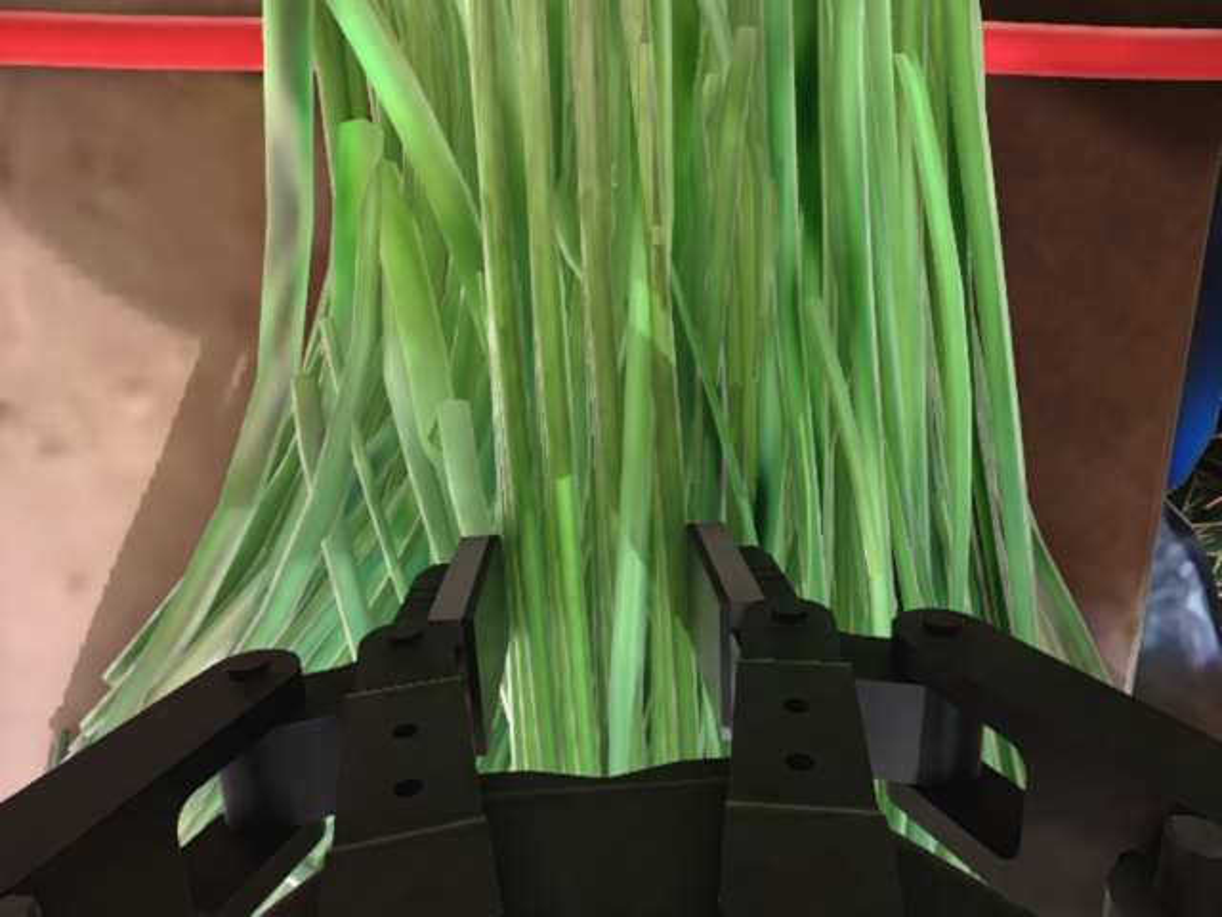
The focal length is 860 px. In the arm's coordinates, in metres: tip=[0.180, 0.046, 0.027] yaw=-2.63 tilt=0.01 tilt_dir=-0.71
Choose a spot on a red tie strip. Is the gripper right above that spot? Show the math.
Red tie strip: at (123, 41)
Spot straight below the gripper: (595, 580)
Offset right in the picture: about -0.099 m
Offset up in the picture: about 0.108 m
Picture right, in the arm's axes = (cos(yaw), sin(yaw)) = (cos(-2.63), sin(-2.63)) = (-0.872, -0.490)
Picture up, in the arm's axes = (-sin(yaw), cos(yaw)) = (0.490, -0.872)
Move = offset right * picture right + offset up * picture up = -0.099 * (-0.872, -0.490) + 0.108 * (0.490, -0.872) = (0.139, -0.046) m
Goal = tip + move = (0.180, 0.046) + (0.139, -0.046) = (0.319, 0.000) m
Length of the move = sqrt(0.139^2 + (-0.046)^2) = 0.146 m
Lined up (within 0.02 m)? 0.146 >= 0.02, so no
